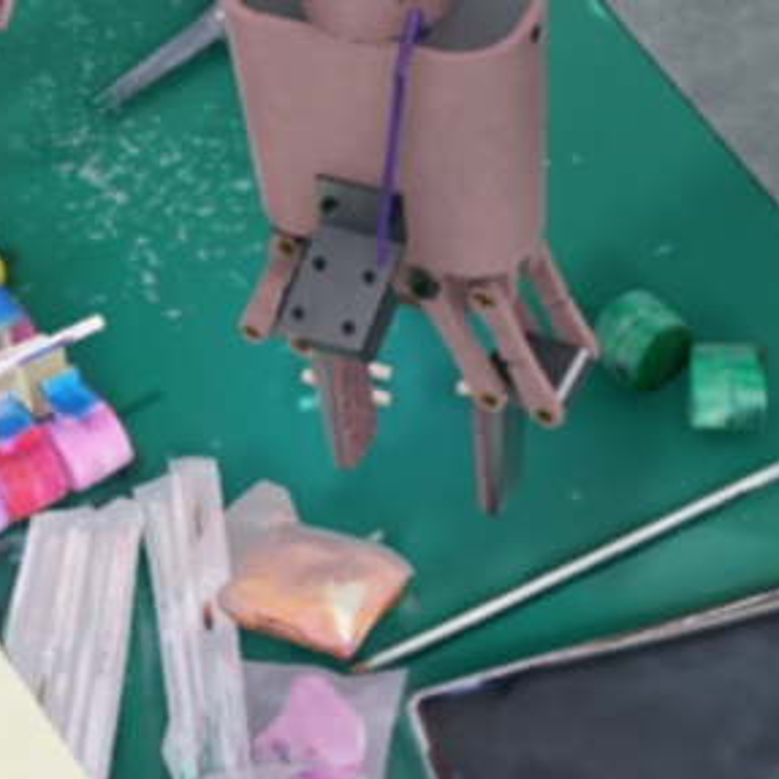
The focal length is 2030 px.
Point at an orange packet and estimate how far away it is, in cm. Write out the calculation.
Location: (256, 590)
Edges: (209, 527), (374, 622)
Span in pixels = sqrt((374 - 209)**2 + (622 - 527)**2) = 190 px
Actual span ~ 7.3 cm
Depth = focal length * actual span / span in pixels = 2030 * 7.3 / 190 = 78.0 cm
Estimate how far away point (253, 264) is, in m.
0.878
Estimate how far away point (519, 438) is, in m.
0.665
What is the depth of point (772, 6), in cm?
208.3
